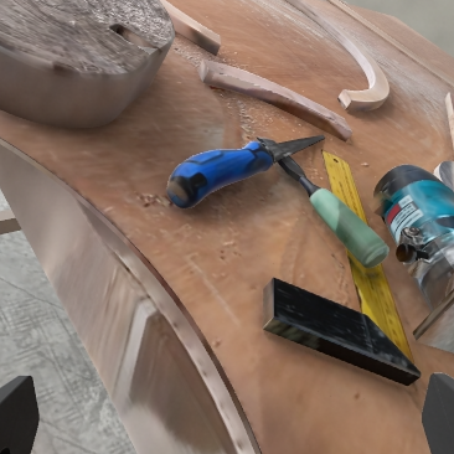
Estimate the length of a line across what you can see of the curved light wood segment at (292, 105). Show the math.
Physical size ≈ 21.7 cm
Edge pixels: (199, 66), (350, 129)
Apparent size = √((350 - 199)² + (129 - 66)²) = 164 px
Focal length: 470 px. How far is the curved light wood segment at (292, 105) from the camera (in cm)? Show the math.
Distance from the camera = focal length · physical size / apparent size = 470 · 21.7 / 164 = 62.2 cm
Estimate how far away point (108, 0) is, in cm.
44.9
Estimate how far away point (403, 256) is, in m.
0.40
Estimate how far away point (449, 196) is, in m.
0.46
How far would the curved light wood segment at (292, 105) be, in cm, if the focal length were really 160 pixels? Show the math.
Distance from the camera = focal length · physical size / apparent size = 160 · 21.7 / 164 = 21.2 cm
